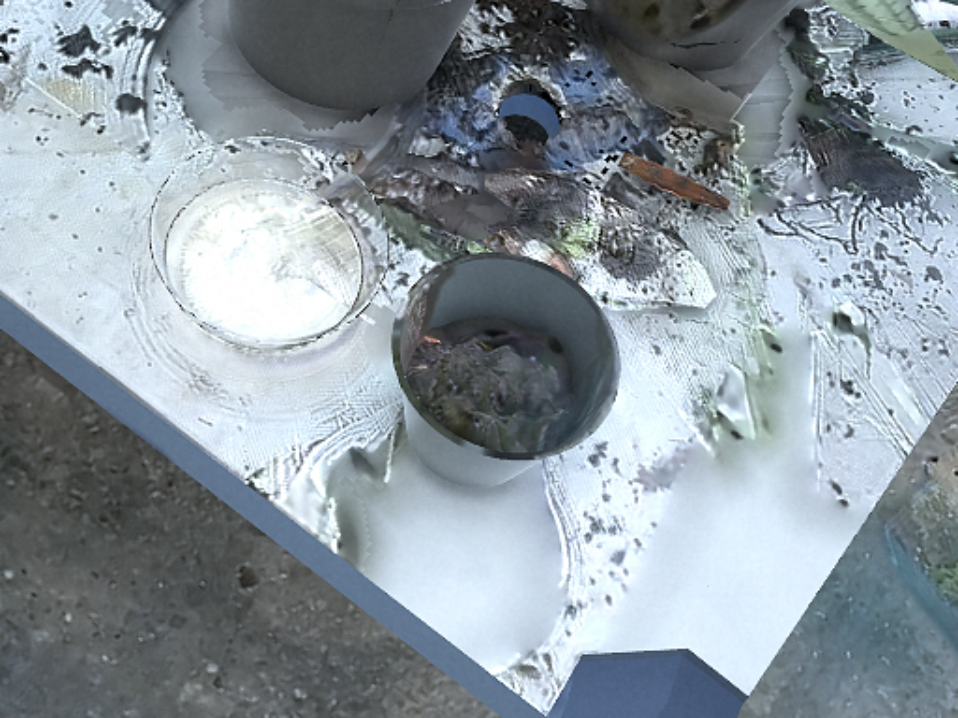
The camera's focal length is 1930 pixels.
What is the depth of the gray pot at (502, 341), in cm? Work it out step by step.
Real span ≈ 12.9 cm
Opposite edges: (449, 259), (546, 457)
Span in pixels = √((546 - 449)² + (457 - 259)²) = 220 px
Distance from the camera = focal length × real span / span in pixels = 1930 × 12.9 / 220 = 113.2 cm
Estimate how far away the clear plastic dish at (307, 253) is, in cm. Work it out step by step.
Real span ≈ 14.1 cm
Opposite edges: (185, 159), (349, 323)
Span in pixels = √((349 - 185)² + (323 - 159)²) = 232 px
Distance from the camera = focal length × real span / span in pixels = 1930 × 14.1 / 232 = 117.3 cm
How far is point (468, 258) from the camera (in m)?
1.095
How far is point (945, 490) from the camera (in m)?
1.902
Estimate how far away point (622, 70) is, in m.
1.301
